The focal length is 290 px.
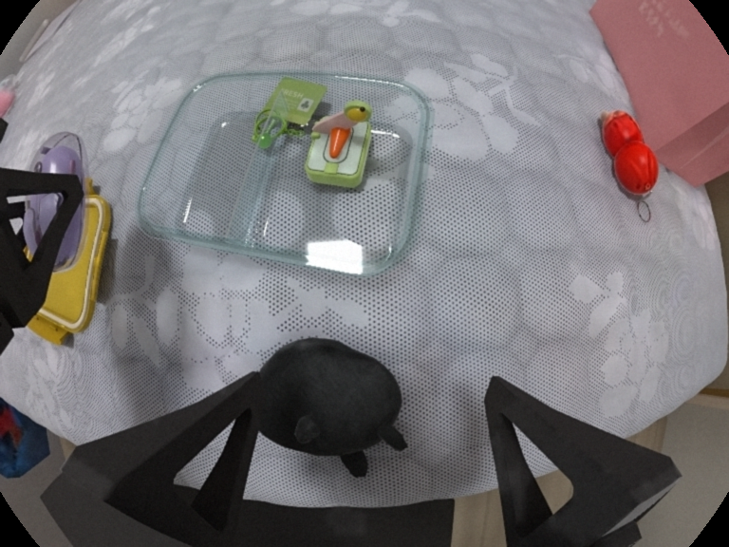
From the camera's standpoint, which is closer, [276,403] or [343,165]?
[276,403]

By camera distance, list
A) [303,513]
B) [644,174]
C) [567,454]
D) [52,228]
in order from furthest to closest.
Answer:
[303,513] > [644,174] > [52,228] > [567,454]

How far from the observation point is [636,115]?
8.79 inches

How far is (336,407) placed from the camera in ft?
0.451

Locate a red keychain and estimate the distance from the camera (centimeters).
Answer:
(626,141), 18.7 centimeters

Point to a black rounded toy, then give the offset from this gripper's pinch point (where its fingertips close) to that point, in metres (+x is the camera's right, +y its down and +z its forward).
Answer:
(316, 377), offset (-0.030, 0.010, 0.042)

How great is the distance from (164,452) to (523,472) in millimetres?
108

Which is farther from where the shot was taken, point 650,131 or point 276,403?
point 650,131

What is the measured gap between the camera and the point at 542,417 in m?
0.064

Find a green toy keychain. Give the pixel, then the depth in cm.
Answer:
[334, 156], 18.2 cm

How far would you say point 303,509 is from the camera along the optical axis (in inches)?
16.05

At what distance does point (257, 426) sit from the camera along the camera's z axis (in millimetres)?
97

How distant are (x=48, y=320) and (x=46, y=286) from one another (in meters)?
0.241

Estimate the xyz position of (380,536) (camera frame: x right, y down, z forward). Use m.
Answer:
(0.030, 0.496, 0.396)

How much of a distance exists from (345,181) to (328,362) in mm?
117

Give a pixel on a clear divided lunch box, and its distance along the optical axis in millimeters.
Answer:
[210, 153], 211 millimeters

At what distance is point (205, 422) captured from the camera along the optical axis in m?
0.064

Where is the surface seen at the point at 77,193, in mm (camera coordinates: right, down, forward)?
(-160, -45, 103)

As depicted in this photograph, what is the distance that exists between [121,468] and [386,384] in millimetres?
135

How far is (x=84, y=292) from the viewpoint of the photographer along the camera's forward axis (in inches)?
7.34

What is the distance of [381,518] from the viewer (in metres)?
0.403
